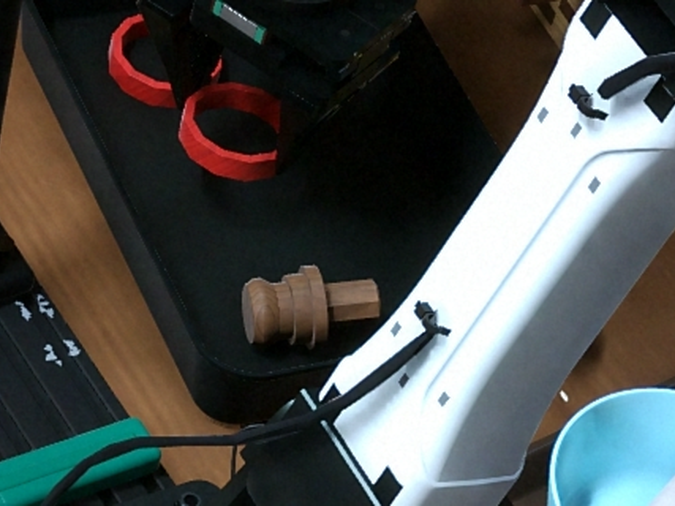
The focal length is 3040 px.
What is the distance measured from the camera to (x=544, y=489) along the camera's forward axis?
1.324 metres

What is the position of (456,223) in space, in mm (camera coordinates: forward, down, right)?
(1423, -14, 56)

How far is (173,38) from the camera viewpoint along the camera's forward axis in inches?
52.54

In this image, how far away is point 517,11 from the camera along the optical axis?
1541mm

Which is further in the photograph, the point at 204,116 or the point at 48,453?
the point at 204,116

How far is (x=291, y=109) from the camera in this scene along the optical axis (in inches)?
51.64

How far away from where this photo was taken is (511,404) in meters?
1.045

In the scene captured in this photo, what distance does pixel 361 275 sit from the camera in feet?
4.550

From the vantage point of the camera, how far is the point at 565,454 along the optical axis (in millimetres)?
1292

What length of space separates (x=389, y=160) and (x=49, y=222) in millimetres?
173

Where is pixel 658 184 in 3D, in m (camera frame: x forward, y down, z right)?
(0.982, -0.022, 0.104)

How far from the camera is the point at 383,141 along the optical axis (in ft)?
4.756

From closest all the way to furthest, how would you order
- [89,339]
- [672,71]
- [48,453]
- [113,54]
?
[672,71] → [48,453] → [89,339] → [113,54]

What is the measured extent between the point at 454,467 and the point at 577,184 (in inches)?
4.75

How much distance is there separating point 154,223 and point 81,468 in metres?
0.232

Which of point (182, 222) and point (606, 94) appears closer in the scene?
point (606, 94)

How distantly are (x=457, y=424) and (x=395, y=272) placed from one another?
14.14 inches
